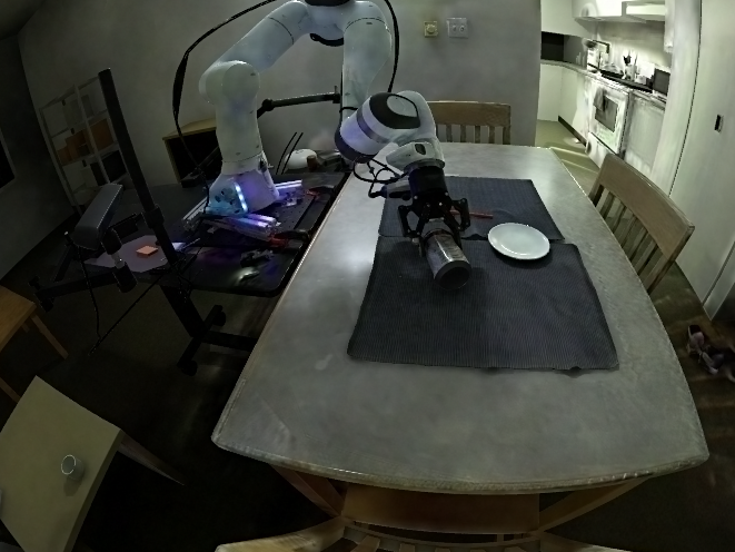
From the camera's viewpoint, the closer of the white plate at (x=519, y=234) and the spot at pixel (x=677, y=347) is the white plate at (x=519, y=234).
From the camera's viewpoint, the farther of the chair at (x=623, y=181) and the spot at pixel (x=532, y=119) is the spot at pixel (x=532, y=119).
A straight line from the spot at pixel (x=292, y=338) to the chair at (x=623, y=181) would be 92.7 cm long.
Of the spot at pixel (x=270, y=270) and the spot at pixel (x=570, y=467), the one with the larger depth is the spot at pixel (x=270, y=270).
Of the two, the spot at pixel (x=292, y=338) and the spot at pixel (x=269, y=512), the farther is the spot at pixel (x=269, y=512).
Along the camera's viewing axis, the spot at pixel (x=450, y=368) is 47.5 cm out.
